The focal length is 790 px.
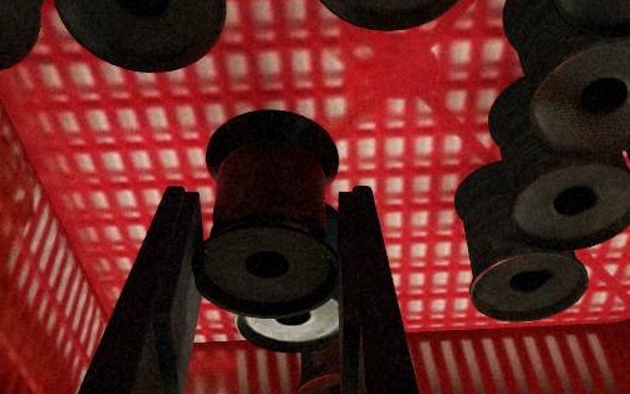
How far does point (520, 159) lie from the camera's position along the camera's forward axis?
18.3 centimetres

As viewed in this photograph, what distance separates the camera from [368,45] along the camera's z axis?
0.19m

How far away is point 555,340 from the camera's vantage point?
0.889 feet

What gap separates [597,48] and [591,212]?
5.1cm

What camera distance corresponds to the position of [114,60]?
0.488 feet

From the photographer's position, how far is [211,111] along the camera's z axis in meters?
0.20

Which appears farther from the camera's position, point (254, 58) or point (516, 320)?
point (516, 320)

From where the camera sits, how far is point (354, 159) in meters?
0.21

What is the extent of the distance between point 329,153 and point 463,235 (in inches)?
2.97

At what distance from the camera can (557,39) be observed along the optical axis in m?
0.16

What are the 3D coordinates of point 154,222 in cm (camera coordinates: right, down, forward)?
(-3.2, 0.5, 15.7)

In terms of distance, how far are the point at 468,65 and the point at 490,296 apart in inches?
2.44

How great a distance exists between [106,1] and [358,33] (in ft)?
0.21

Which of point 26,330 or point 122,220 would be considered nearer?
point 26,330

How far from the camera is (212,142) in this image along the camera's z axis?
0.18 metres

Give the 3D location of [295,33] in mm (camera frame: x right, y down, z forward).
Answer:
(-5, -38, 184)
